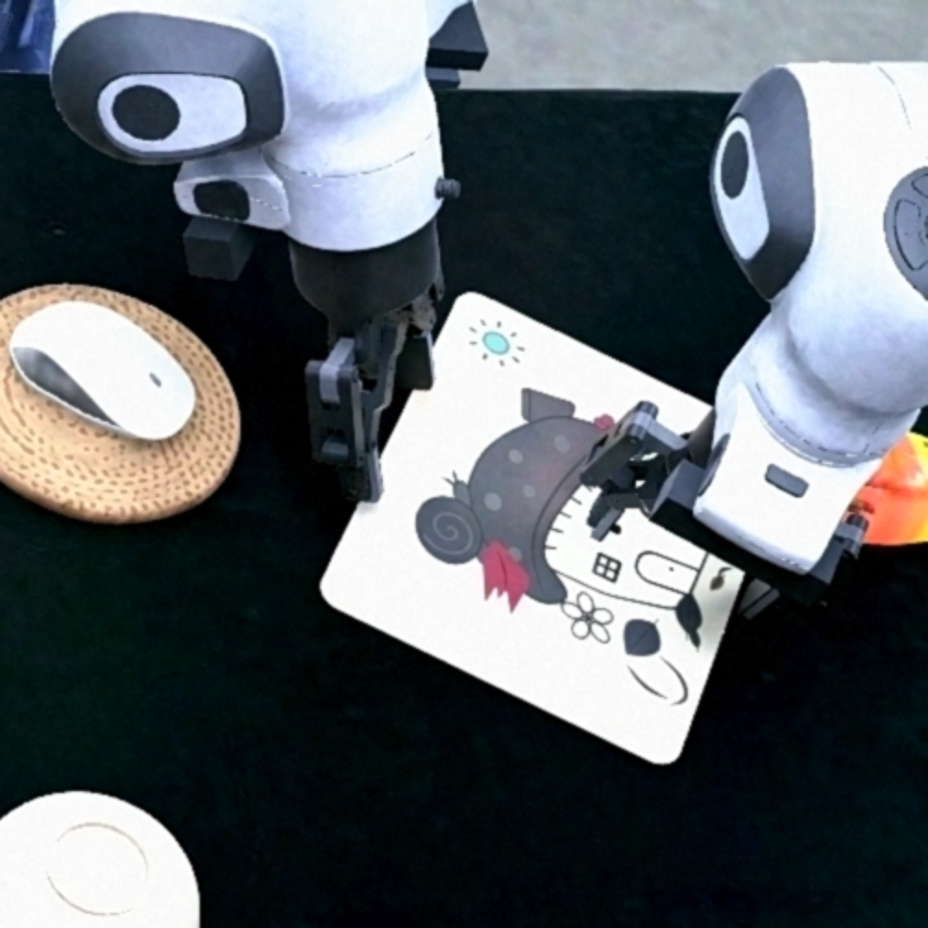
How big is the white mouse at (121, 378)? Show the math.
Actual size ≈ 10.0 cm
Edge pixels: (24, 320), (188, 418)
Size in the image = √((188 - 24)² + (418 - 320)²) = 191 px
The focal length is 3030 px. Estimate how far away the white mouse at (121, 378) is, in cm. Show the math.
Depth = focal length · actual size / size in the image = 3030 · 10.0 / 191 = 158.6 cm
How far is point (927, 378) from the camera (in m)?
1.389
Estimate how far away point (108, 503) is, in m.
1.543
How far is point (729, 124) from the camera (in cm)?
145.2
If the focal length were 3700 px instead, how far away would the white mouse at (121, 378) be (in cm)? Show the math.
Depth = focal length · actual size / size in the image = 3700 · 10.0 / 191 = 193.7 cm
